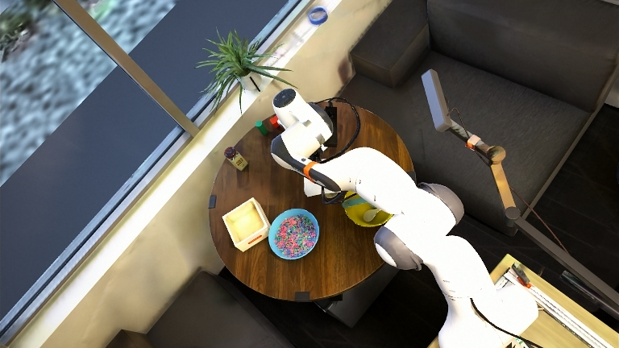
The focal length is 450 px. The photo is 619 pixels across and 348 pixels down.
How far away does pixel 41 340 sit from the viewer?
6.271 feet

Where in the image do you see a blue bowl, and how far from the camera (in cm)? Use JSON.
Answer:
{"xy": [298, 211], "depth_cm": 151.6}

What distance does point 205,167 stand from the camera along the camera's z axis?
6.968ft

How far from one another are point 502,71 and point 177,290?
2057mm

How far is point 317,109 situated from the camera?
1.196 metres

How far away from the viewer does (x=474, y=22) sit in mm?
2161

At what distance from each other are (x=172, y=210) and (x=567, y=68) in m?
1.906

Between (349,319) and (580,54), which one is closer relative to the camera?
(580,54)

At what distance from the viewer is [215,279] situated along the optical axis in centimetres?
229.7

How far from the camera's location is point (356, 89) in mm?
2559

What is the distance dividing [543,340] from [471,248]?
675mm

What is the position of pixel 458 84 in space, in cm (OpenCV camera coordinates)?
(78.5, -47.0, 237.8)

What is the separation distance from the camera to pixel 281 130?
5.796ft

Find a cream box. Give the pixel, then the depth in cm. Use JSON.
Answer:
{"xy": [247, 220], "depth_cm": 162.2}

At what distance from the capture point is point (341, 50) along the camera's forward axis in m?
2.489

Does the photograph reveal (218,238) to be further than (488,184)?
No

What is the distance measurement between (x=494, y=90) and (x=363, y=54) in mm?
701

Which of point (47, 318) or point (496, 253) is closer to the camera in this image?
point (47, 318)

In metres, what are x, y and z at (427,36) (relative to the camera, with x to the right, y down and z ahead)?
(0.653, -0.760, 2.490)

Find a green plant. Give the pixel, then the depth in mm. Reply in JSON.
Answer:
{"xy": [251, 75], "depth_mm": 2067}
